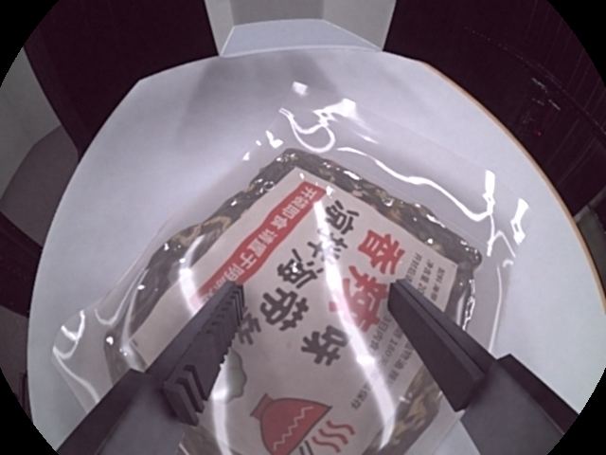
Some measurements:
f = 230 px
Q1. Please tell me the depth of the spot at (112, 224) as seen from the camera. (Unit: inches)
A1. 4.7 in

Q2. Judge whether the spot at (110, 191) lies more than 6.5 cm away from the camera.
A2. yes

